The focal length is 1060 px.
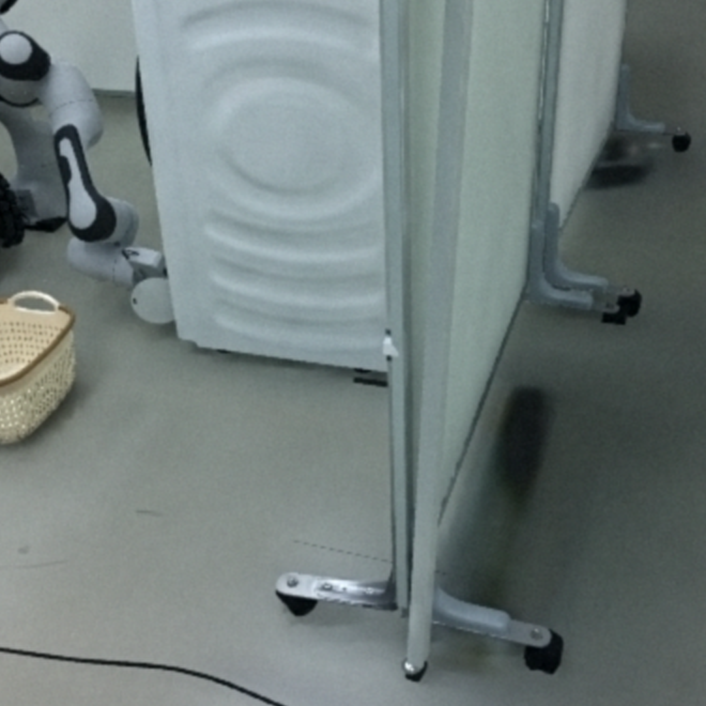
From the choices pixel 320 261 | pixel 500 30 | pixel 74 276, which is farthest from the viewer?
pixel 74 276

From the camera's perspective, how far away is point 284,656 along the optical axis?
147.4 centimetres

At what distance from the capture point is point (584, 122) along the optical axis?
2.490 metres

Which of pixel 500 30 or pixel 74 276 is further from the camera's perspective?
pixel 74 276

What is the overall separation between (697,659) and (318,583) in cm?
52.2

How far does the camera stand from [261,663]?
1.463 meters

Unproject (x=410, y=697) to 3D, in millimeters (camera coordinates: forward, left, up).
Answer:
(1411, -75, -456)

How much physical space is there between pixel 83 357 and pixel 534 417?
91.3cm

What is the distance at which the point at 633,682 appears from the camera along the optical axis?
1426 millimetres

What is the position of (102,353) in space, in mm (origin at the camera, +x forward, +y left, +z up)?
(2166, 519, -2)

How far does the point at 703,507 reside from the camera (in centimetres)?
171.8

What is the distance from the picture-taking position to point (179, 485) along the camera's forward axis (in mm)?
1797

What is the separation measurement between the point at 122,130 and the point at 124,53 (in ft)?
0.801

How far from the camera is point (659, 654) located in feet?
4.810

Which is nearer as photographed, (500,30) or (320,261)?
(500,30)

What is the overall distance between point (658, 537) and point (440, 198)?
778mm

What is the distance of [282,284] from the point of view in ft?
6.560

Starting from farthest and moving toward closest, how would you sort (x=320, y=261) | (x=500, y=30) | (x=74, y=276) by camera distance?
(x=74, y=276) → (x=320, y=261) → (x=500, y=30)

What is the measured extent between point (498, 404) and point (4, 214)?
1.283m

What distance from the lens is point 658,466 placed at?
1.809 meters

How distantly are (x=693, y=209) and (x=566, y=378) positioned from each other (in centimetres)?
85.2

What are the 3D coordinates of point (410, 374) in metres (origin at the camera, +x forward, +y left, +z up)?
(1.275, -0.067, -0.026)
